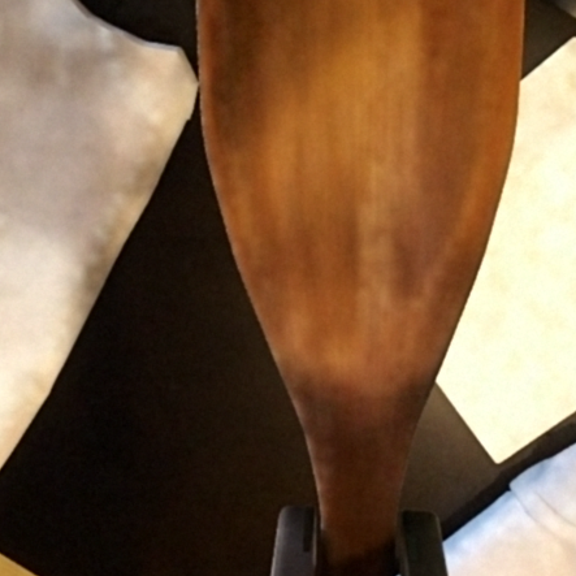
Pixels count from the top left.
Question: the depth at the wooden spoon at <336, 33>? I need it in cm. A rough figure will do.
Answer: 12 cm

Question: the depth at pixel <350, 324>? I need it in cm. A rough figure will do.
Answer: 13 cm

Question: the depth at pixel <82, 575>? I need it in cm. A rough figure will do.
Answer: 49 cm

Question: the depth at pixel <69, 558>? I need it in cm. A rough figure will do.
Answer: 49 cm

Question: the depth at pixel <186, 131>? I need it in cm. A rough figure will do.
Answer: 43 cm

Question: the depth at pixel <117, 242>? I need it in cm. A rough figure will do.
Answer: 43 cm

